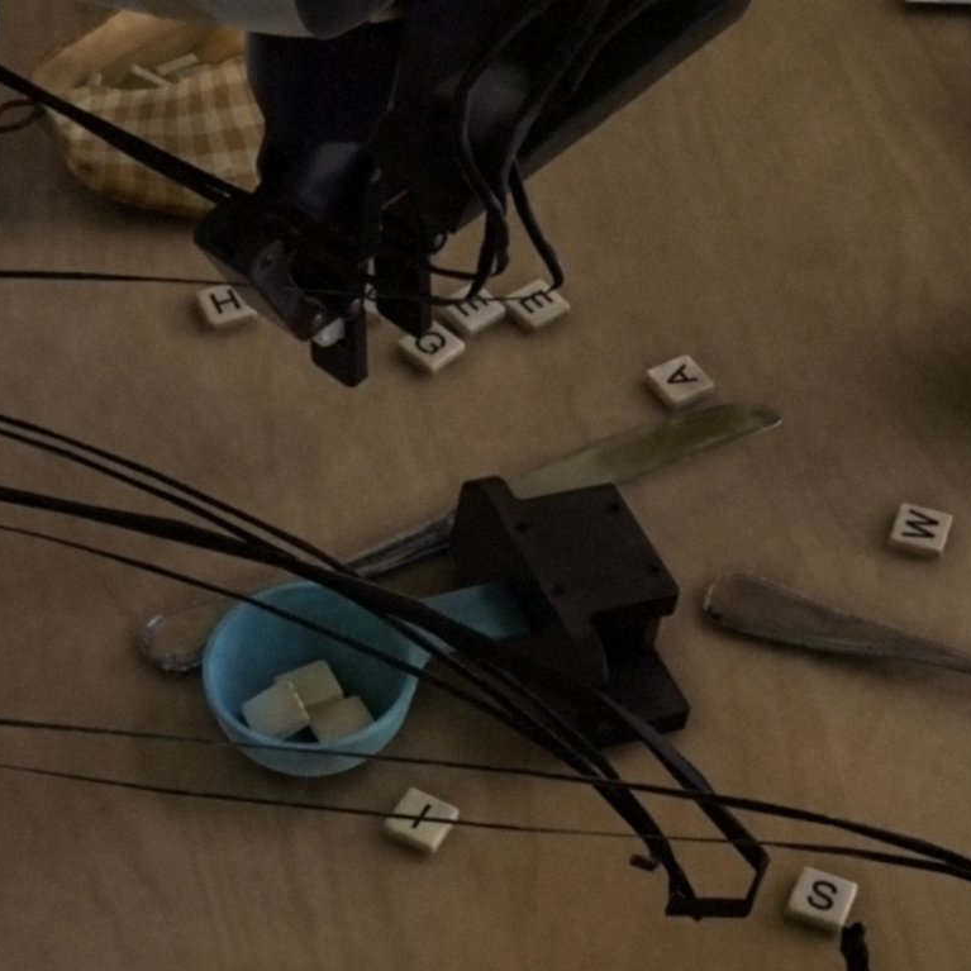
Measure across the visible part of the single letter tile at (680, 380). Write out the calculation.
Physical span ≈ 1.9 cm
Endpoints: (655, 392), (702, 371)
Span in the image = √((702 − 655)² + (392 − 371)²) = 51 px
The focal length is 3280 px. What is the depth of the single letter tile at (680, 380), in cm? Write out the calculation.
Distance from the camera = focal length × physical span ÷ span in the image = 3280 × 1.9 ÷ 51 = 122.2 cm
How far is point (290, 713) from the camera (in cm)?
108.6
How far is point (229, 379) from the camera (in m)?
1.21
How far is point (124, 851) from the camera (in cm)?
107.1
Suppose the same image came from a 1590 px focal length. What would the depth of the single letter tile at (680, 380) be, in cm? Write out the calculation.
Distance from the camera = focal length × physical span ÷ span in the image = 1590 × 1.9 ÷ 51 = 59.2 cm
